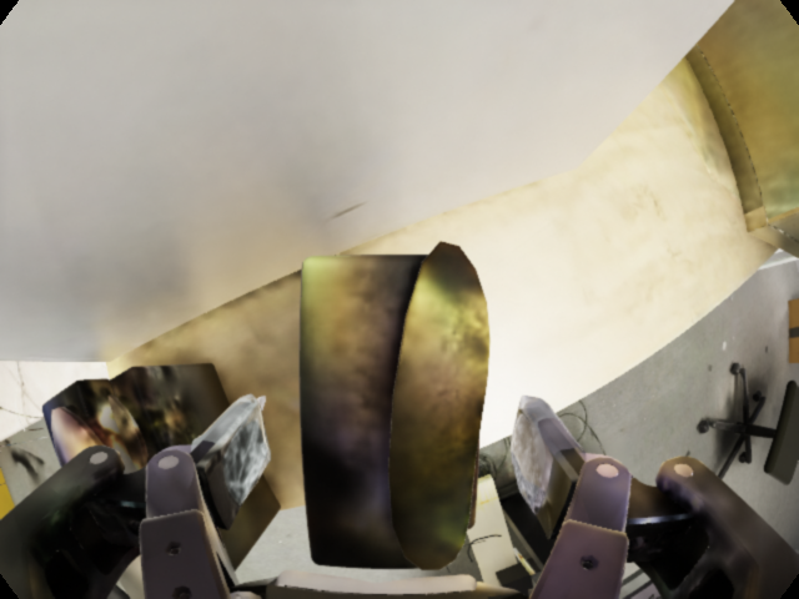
finger-to-surface at (682, 209) gap:
14.5 inches
the surface at (549, 311) depth (from camera):
9.5 inches
in-plane offset from the gripper axis to the surface at (502, 312):
right by 3.2 inches and up by 0.4 inches
required lateral move for the surface at (549, 311):
right
gripper advance to level with the surface at (502, 312):
5.2 inches
